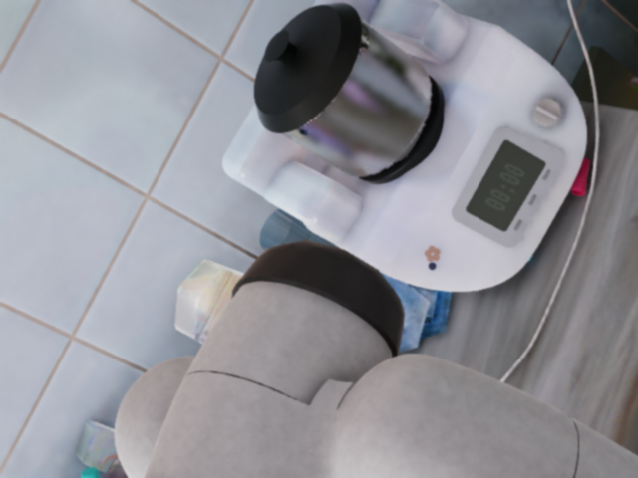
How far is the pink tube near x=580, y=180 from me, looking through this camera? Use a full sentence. In this image, the depth of the pink tube near x=580, y=180 is roughly 1.54 metres.
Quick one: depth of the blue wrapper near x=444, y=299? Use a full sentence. From where the picture was taken, the blue wrapper near x=444, y=299 is about 1.64 metres away.
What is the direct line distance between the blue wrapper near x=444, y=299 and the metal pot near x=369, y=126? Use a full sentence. The direct distance between the blue wrapper near x=444, y=299 and the metal pot near x=369, y=126 works out to 0.26 metres.
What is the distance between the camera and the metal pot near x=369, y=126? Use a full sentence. The metal pot near x=369, y=126 is at a depth of 1.50 metres.
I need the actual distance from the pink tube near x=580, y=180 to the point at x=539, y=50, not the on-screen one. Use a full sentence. The point at x=539, y=50 lies at a distance from the pink tube near x=580, y=180 of about 0.56 metres.
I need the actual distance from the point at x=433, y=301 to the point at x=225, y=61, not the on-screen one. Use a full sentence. Going straight from the point at x=433, y=301 to the point at x=225, y=61 covers 0.42 metres.
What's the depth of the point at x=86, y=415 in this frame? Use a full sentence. In camera coordinates, the point at x=86, y=415 has a depth of 1.76 metres.
